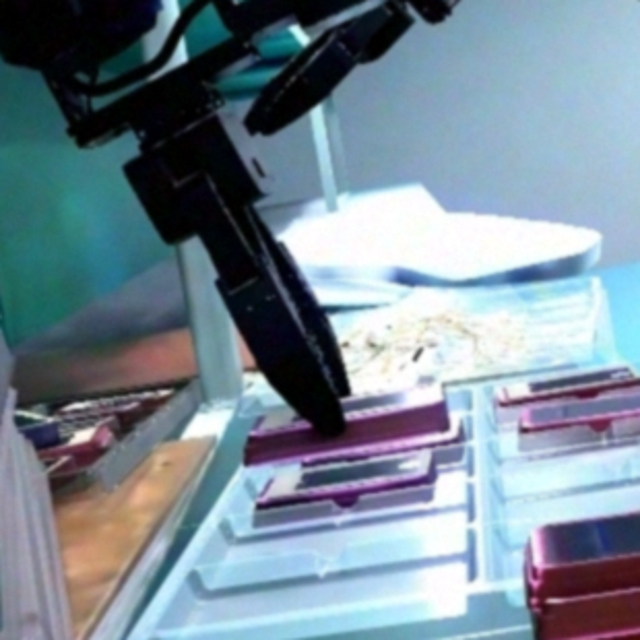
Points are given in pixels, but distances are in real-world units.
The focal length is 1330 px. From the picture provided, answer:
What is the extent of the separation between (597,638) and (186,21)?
0.366 m

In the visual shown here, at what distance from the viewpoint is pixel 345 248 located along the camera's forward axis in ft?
6.193

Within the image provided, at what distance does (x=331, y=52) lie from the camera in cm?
99.7

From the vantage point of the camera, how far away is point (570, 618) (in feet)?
1.619

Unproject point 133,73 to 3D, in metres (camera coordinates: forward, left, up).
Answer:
(0.677, 0.094, 0.125)

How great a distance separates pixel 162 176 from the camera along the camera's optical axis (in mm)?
648

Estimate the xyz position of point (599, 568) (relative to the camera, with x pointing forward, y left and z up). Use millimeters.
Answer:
(493, -104, -93)

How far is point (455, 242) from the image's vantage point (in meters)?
1.835

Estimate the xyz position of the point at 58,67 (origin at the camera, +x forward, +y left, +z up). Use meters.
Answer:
(0.581, 0.113, 0.110)

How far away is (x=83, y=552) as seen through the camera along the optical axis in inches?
30.33

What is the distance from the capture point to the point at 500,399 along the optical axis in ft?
3.033

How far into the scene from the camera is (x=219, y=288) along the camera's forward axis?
0.644 m

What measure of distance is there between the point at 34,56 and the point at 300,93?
1.469 ft

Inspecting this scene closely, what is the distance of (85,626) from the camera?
642 mm
